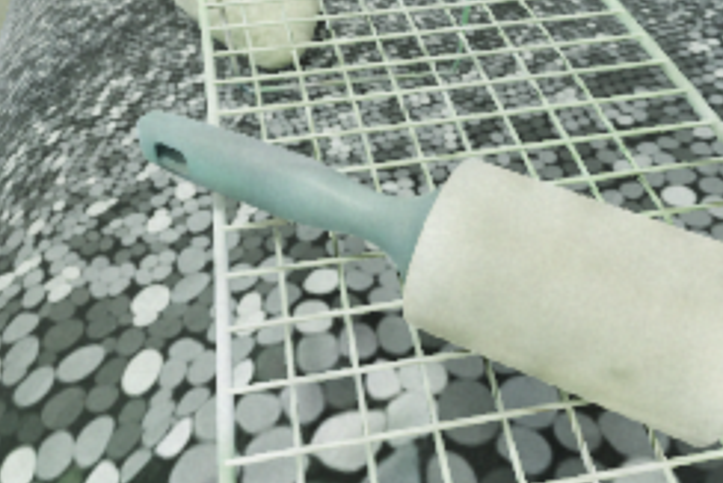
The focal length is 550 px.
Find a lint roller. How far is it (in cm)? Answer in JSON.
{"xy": [712, 339], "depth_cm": 14.6}
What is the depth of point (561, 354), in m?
0.163
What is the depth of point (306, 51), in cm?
61.8
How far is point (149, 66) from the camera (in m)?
0.604
